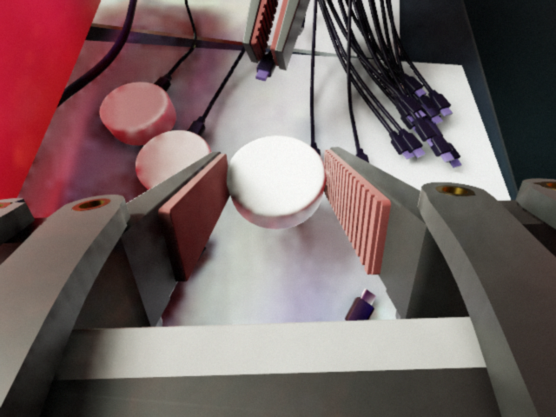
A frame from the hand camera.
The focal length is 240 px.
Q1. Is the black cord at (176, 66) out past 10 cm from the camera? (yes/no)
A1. yes

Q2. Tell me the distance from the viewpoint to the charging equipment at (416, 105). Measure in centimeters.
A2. 18 cm

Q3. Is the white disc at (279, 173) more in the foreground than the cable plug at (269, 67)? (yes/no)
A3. yes

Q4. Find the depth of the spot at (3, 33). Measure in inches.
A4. 5 in

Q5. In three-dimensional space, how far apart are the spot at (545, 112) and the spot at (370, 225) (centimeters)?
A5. 172 cm

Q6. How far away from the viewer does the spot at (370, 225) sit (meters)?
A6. 0.06 m

